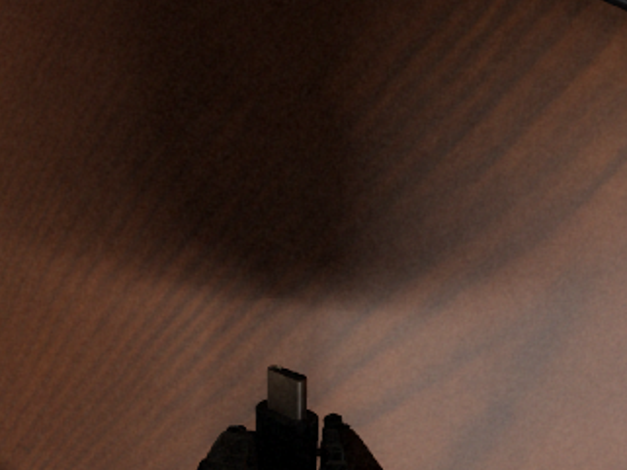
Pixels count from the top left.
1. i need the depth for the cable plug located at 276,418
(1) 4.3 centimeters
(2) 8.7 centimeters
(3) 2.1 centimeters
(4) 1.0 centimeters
2
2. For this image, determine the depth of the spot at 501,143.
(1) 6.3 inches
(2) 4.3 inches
2
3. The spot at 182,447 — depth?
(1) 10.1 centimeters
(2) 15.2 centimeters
2
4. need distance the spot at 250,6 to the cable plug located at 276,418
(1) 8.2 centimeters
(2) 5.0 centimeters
1
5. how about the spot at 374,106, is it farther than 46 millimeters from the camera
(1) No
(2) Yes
2
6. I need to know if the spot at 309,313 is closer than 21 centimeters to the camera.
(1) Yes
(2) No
1
